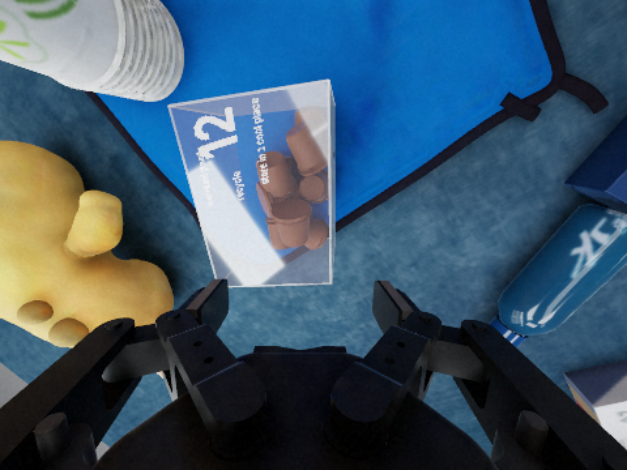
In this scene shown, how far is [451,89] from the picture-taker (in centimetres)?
17.7

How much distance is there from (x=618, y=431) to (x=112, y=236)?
48.8cm

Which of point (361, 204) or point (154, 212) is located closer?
point (361, 204)

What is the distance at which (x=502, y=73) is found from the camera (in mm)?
170

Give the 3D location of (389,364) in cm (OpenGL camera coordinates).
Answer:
(2.1, -3.5, -6.7)

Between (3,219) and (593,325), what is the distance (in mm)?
502

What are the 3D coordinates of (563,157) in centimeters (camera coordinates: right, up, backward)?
(18.9, 5.9, -18.7)

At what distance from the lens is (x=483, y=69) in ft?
0.56

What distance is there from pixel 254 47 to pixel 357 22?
0.249ft

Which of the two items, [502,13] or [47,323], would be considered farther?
[47,323]

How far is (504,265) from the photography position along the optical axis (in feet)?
0.73

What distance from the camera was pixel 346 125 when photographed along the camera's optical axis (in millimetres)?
193

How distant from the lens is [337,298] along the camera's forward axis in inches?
10.15

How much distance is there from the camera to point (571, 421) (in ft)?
0.19

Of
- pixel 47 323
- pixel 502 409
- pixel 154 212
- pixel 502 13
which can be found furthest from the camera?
pixel 154 212

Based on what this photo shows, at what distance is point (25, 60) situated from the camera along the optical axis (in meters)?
0.12

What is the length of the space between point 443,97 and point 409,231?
107mm
